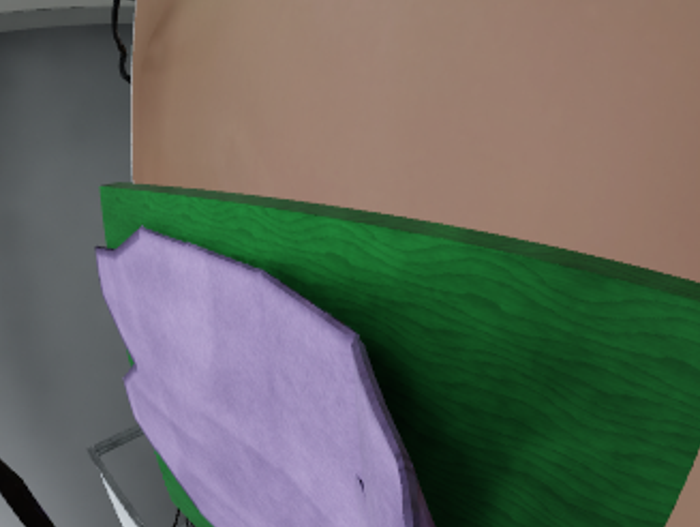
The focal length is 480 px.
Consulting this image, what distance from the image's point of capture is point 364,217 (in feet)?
0.604

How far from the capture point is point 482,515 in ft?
0.530

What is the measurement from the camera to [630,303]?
11.0 cm

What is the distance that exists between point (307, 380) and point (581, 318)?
0.372 ft

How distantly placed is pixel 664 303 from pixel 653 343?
0.012 meters

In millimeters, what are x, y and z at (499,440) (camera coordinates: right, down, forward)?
(51, 60, 149)

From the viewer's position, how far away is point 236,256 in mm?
241

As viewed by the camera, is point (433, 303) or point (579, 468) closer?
point (579, 468)

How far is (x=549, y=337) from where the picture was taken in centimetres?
13.0

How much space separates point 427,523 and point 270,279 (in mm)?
138

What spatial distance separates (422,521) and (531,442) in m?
0.072

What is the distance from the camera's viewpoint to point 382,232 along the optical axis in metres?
0.168

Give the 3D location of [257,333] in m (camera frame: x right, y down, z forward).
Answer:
(-0.046, 0.033, 0.233)

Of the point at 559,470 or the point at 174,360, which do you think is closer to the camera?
the point at 559,470

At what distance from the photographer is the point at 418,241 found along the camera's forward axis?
15.7cm

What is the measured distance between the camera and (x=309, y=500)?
0.233 meters

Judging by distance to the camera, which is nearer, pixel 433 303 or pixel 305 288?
pixel 433 303
